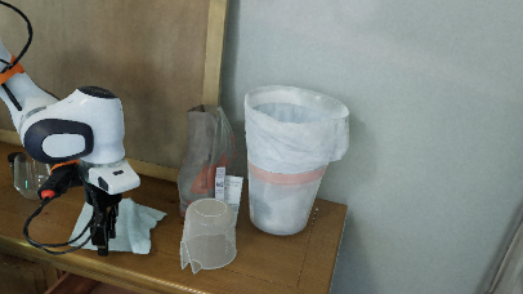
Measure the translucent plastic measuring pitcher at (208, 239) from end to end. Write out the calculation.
Physical span ≈ 15.7 cm
Edge pixels: (208, 198), (208, 269)
Apparent span = 269 - 198 = 71 px
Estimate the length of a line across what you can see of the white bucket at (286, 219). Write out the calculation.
Physical span ≈ 16.1 cm
Edge pixels: (248, 197), (311, 207)
Apparent span = √((311 - 248)² + (207 - 197)²) = 64 px
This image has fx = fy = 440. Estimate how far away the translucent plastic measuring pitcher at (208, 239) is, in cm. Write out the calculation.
Distance from the camera = focal length × physical span / apparent span = 440 × 15.7 / 71 = 97.3 cm
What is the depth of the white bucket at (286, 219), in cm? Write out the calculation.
Distance from the camera = focal length × physical span / apparent span = 440 × 16.1 / 64 = 110.7 cm
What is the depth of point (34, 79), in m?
1.269
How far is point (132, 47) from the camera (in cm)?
116.2
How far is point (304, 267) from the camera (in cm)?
102.2
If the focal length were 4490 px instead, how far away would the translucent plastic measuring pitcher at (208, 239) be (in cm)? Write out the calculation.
Distance from the camera = focal length × physical span / apparent span = 4490 × 15.7 / 71 = 992.9 cm
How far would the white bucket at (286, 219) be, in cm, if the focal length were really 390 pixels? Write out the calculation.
Distance from the camera = focal length × physical span / apparent span = 390 × 16.1 / 64 = 98.1 cm
